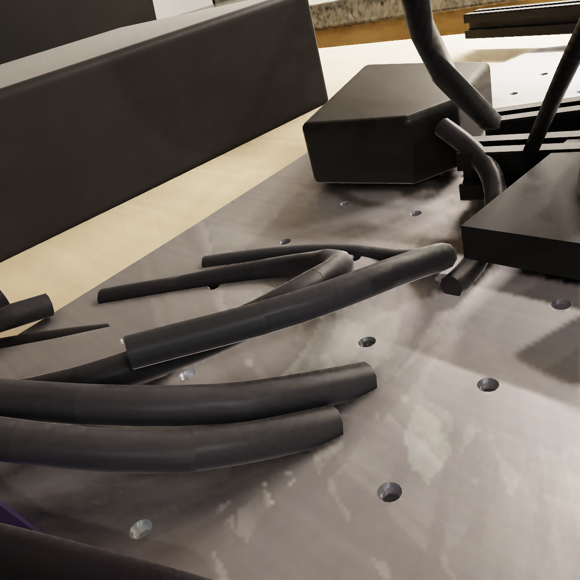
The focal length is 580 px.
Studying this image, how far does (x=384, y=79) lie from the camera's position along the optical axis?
31.5cm

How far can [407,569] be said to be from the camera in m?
0.11

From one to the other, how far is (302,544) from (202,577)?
0.03 meters

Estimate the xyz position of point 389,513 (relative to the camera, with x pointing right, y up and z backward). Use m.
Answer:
(0.021, -0.046, -0.119)

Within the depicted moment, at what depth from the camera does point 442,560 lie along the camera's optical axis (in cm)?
10.8

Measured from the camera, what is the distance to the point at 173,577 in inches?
3.51

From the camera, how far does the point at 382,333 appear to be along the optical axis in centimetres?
17.5

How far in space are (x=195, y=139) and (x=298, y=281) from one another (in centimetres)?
26.0

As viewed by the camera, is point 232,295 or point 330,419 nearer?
point 330,419

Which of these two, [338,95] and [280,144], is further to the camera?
[280,144]

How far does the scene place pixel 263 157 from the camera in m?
0.39

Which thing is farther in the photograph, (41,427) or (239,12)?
(239,12)

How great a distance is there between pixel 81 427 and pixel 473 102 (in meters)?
0.12

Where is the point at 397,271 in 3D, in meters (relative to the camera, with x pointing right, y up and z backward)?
(0.030, 0.005, -0.160)

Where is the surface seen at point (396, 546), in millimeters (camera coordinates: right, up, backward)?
(21, -50, -113)

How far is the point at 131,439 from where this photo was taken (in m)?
0.13

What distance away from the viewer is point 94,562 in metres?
0.09

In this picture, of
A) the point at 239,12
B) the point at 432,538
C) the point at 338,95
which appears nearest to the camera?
the point at 432,538

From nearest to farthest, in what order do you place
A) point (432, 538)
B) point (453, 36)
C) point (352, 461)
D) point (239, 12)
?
point (432, 538) → point (352, 461) → point (239, 12) → point (453, 36)

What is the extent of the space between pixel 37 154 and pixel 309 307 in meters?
0.25

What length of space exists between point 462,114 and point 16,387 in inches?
8.32

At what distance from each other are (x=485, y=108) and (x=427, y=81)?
0.14m

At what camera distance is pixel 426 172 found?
0.26m
